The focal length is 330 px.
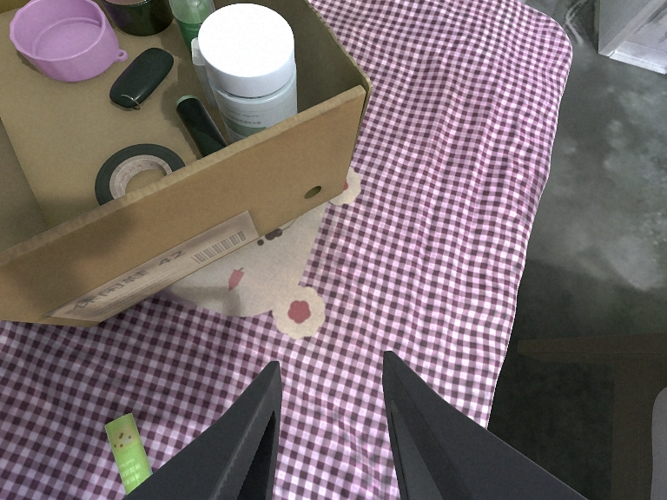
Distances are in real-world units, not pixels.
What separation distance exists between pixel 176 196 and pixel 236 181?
0.029 meters

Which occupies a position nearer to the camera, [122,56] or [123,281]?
[123,281]

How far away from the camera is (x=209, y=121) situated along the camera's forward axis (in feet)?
0.823

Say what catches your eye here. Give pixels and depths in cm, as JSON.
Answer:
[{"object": "pink plastic container", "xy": [44, 36], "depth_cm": 27.9}, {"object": "black tape roll", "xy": [117, 182], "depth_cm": 23.8}, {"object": "black cosmetic tube", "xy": [188, 109], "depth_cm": 24.9}, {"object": "black case", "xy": [136, 77], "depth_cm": 26.2}]

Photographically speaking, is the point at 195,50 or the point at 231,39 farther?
the point at 195,50

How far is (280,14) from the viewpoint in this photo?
0.686 ft

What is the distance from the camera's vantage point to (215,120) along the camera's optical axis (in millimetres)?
272

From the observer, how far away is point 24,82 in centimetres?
26.8

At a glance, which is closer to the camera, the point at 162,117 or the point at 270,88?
the point at 270,88

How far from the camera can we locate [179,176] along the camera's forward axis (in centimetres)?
13.9

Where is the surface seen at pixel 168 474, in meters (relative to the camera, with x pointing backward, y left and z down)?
(-0.057, 0.028, 0.038)

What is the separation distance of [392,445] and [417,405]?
33 mm

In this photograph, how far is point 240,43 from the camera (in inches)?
6.71

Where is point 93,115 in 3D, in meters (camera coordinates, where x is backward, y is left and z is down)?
(-0.265, 0.191, -0.107)

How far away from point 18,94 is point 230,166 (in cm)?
24.9

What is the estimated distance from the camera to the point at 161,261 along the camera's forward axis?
194 mm

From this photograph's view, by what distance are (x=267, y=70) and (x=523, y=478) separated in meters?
0.182

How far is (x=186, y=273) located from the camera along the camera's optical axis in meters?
0.231
